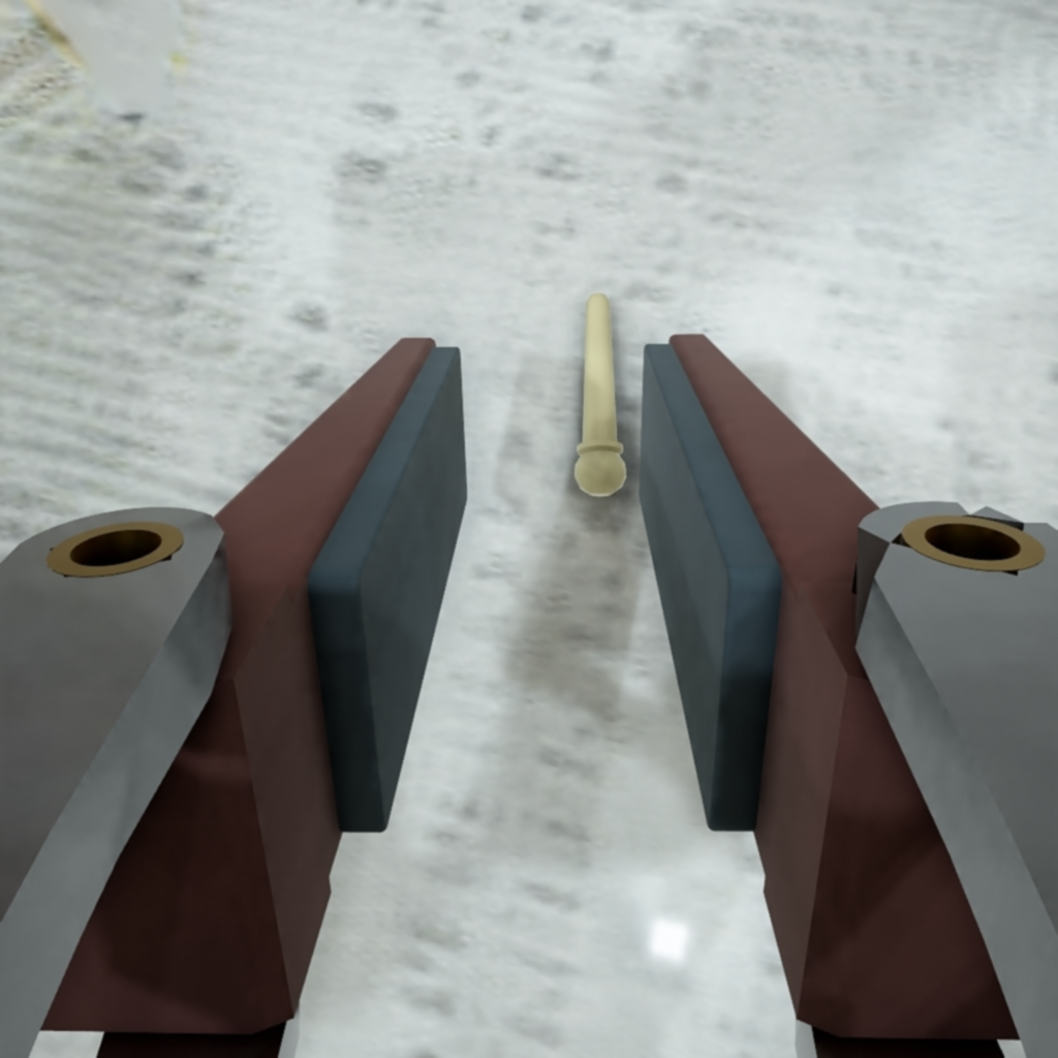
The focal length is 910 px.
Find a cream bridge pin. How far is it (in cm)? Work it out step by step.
Pixel: (605, 478)
Edge pixels: (600, 293), (600, 495)
Span in pixels = 495 − 293 = 202 px
Actual span ≈ 3.0 cm
Distance = focal length × actual span / span in pixels = 910 × 3.0 / 202 = 13.5 cm
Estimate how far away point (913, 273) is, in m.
0.135
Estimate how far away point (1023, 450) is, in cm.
13.2
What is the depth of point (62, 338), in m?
0.140
